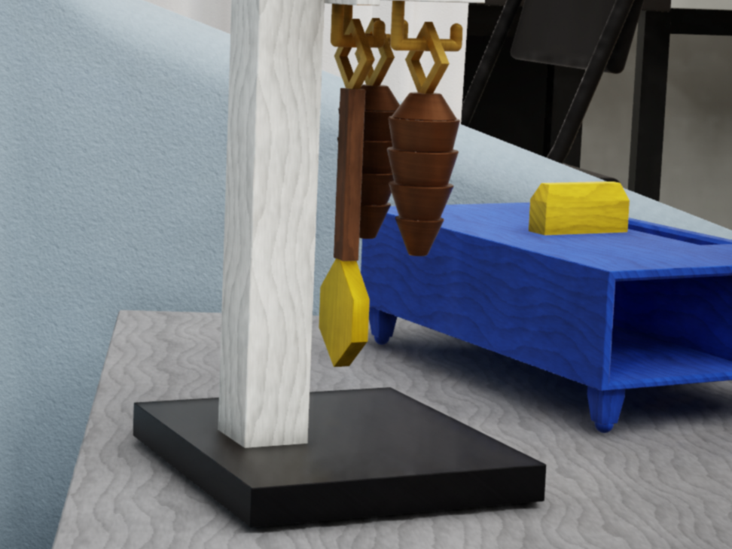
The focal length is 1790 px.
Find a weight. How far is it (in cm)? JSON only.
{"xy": [431, 169], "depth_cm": 56.3}
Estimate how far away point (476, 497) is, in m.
0.55
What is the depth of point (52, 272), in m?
0.92
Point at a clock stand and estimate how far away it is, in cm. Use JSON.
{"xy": [398, 450], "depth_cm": 57.3}
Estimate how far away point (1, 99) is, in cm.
90.8
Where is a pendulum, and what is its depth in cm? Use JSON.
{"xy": [338, 285], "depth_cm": 58.6}
